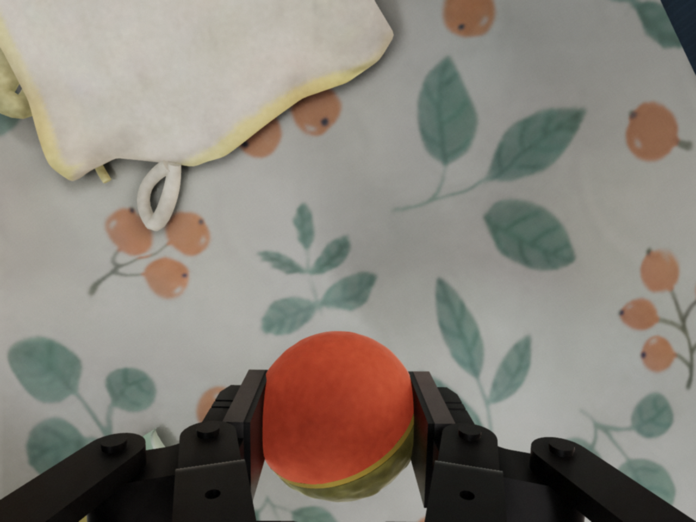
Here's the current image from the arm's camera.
> Could you check which is nearer to the camera, the point at (694, 358) or the point at (502, 497)?
Options: the point at (694, 358) | the point at (502, 497)
the point at (502, 497)
> Work out how far the point at (261, 315) is from the point at (23, 334).
Options: 108 mm | 58 mm
108 mm
> From where this photo was taken, how far away is the point at (277, 71)?
Options: 195 mm | 46 mm | 95 mm | 23 mm
195 mm
> At what distance from the camera does the point at (261, 315) appear?
Options: 344 mm | 148 mm | 524 mm | 226 mm
226 mm
> Can you tell how far the point at (601, 158) is from the camera?
Options: 371 mm | 218 mm
218 mm
